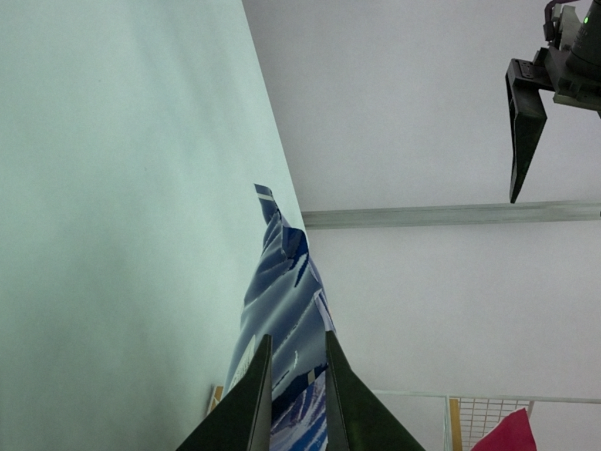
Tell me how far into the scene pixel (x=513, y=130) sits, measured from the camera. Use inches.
approximately 16.6 in
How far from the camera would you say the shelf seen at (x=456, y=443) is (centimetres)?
approximately 44.4 cm
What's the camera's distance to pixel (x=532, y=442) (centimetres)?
approximately 37.2 cm
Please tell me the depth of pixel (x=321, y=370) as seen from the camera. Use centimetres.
approximately 16.0 cm
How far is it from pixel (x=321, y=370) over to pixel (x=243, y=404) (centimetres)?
approximately 3.2 cm
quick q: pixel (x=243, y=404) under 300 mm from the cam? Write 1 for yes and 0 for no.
1
